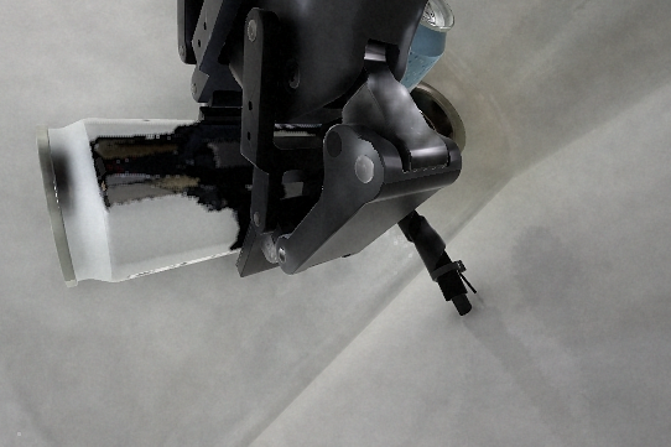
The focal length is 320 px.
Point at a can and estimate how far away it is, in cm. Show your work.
Location: (180, 202)
Opposite edges: (140, 119), (159, 271)
Size in pixels = √((159 - 140)² + (271 - 119)²) = 153 px
Real size ≈ 5.3 cm
Distance = focal length · real size / size in pixels = 320 · 5.3 / 153 = 11.1 cm
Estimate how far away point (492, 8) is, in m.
0.361
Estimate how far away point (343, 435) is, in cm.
9.6
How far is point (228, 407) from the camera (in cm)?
15.7
